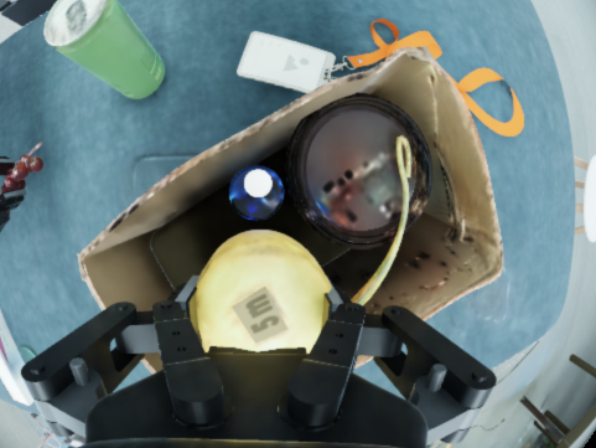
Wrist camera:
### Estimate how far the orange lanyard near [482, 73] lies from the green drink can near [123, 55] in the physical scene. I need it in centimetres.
42.6

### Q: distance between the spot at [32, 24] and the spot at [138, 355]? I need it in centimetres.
49.2

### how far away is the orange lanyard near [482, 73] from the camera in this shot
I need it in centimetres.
28.6

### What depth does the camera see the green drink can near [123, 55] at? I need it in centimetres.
15.4

